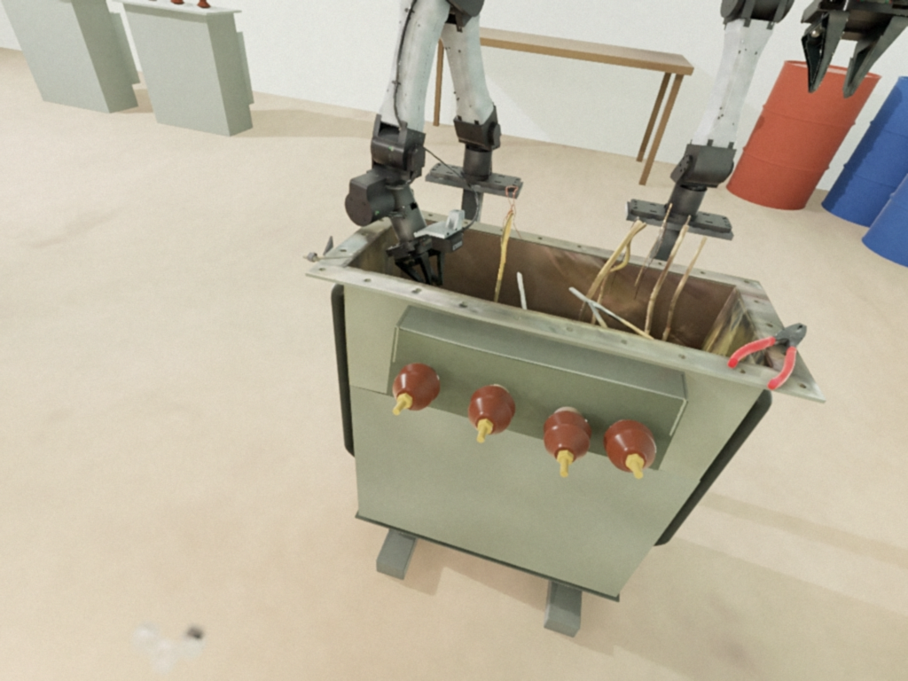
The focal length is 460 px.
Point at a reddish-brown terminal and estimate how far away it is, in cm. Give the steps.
Position in the image: (638, 445)
Opposite edges: (616, 467), (644, 424)
Span in the image = √((644 − 616)² + (467 − 424)²) = 51 px
Physical span ≈ 7.1 cm
Distance = focal length × physical span / span in the image = 460 × 7.1 / 51 = 64.0 cm
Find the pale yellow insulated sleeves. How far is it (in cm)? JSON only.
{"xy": [636, 227], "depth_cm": 80.2}
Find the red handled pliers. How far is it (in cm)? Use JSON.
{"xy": [794, 339], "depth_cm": 68.7}
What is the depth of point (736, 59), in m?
0.789
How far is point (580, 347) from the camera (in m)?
0.706
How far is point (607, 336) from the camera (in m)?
0.659
